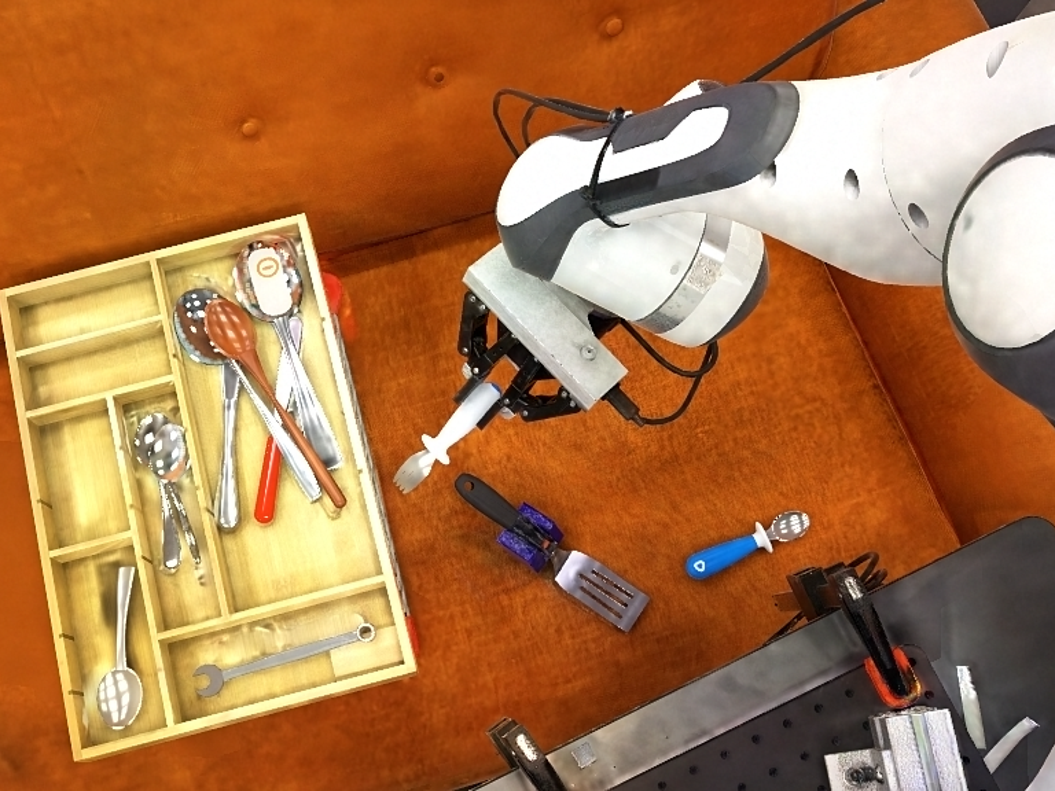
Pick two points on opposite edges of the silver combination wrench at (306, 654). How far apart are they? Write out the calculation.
Real span ≈ 15.2 cm
Edges: (210, 680), (376, 636)
Span in the image = √((376 - 210)² + (680 - 636)²) = 172 px
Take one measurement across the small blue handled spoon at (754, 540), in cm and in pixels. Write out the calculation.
Real span ≈ 13.4 cm
Edges: (685, 566), (810, 520)
Span in the image = √((810 - 685)² + (566 - 520)²) = 133 px
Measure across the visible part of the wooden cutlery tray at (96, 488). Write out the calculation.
Real span ≈ 44.4 cm
Edges: (150, 252), (249, 719)
Span in the image = √((249 - 150)² + (719 - 252)²) = 477 px
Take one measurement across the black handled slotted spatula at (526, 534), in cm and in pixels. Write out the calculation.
Real span ≈ 22.3 cm
Edges: (454, 486), (641, 611)
Span in the image = √((641 - 454)² + (611 - 486)²) = 225 px
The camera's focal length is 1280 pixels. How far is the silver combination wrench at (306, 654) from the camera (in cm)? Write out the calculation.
Depth = focal length · real span / span in the image = 1280 · 15.2 / 172 = 113.1 cm
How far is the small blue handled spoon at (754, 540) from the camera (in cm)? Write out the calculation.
Depth = focal length · real span / span in the image = 1280 · 13.4 / 133 = 129.0 cm
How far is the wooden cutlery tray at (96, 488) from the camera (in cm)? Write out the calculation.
Depth = focal length · real span / span in the image = 1280 · 44.4 / 477 = 119.1 cm
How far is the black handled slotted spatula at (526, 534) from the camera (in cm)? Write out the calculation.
Depth = focal length · real span / span in the image = 1280 · 22.3 / 225 = 126.9 cm
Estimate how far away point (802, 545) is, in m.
1.269
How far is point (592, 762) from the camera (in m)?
0.939
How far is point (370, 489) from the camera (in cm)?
114.7
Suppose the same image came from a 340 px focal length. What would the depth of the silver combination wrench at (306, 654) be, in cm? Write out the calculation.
Depth = focal length · real span / span in the image = 340 · 15.2 / 172 = 30.0 cm
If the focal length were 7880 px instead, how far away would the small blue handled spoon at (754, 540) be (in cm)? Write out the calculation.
Depth = focal length · real span / span in the image = 7880 · 13.4 / 133 = 793.9 cm
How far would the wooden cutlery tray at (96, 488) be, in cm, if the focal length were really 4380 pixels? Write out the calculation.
Depth = focal length · real span / span in the image = 4380 · 44.4 / 477 = 407.7 cm
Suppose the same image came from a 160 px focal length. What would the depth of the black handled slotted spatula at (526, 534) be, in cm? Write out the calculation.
Depth = focal length · real span / span in the image = 160 · 22.3 / 225 = 15.9 cm
